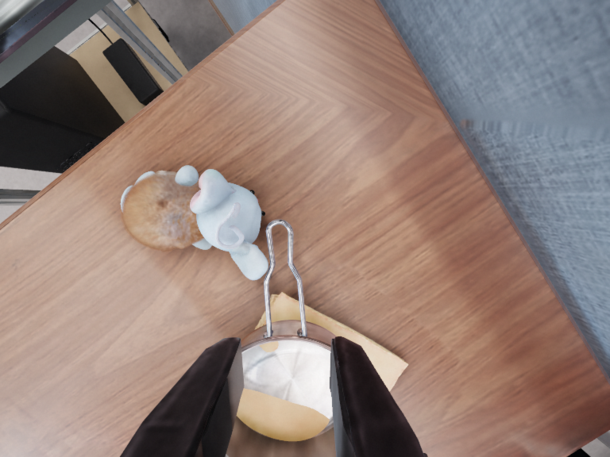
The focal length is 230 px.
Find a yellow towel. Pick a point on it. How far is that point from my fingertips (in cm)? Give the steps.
Where the fingertips would meet: pixel (286, 361), depth ≈ 8.8 cm
Yellow towel: pixel (281, 423), depth ≈ 15.6 cm
Ahead = object depth - fingertip depth = 15.6 - 8.8 = 6.8 cm
Right of the fingertips ≈ -0.9 cm
Down from the fingertips ≈ 8.3 cm
Distance = sqrt(ahead^2 + right^2 + down^2) = sqrt(6.8^2 + (-0.9)^2 + 8.3^2) = 10.8 cm
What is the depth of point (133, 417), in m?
0.165
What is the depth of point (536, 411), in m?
0.170
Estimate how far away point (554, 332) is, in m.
0.162
